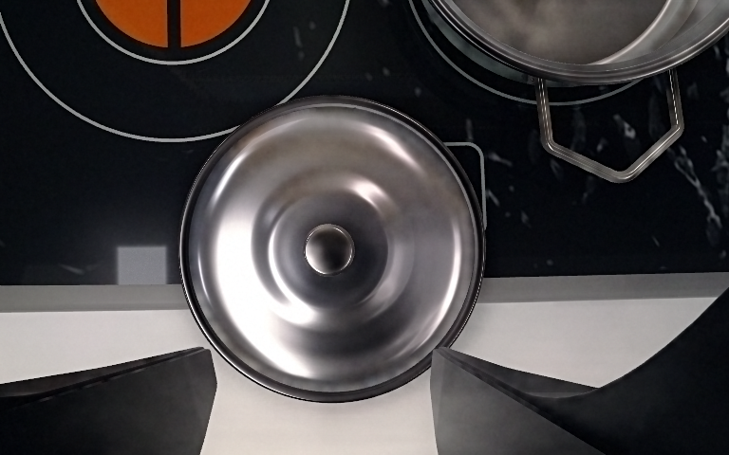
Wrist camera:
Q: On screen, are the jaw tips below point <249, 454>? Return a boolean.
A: false
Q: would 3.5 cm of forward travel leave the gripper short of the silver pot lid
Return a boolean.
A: true
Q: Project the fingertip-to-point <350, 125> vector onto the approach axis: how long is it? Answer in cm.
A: 7.2 cm
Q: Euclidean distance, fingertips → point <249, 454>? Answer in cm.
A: 7.4 cm
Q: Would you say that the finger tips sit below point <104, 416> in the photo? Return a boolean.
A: false
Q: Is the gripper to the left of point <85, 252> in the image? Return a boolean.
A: false
